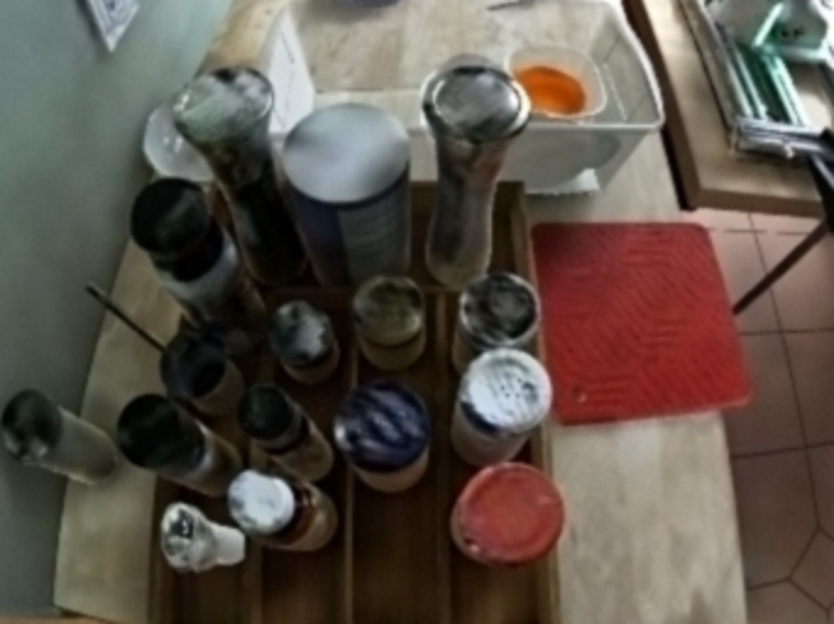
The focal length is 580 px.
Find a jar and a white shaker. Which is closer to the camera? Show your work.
Jar: pixel (267, 419), depth ≈ 26.1 cm
White shaker: pixel (483, 449), depth ≈ 34.8 cm
Compare the depths: 26.1 < 34.8
Answer: jar
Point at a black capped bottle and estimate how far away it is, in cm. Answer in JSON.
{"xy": [238, 314], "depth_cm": 37.0}
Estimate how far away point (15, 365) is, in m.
0.301
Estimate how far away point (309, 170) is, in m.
0.356
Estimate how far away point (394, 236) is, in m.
0.410
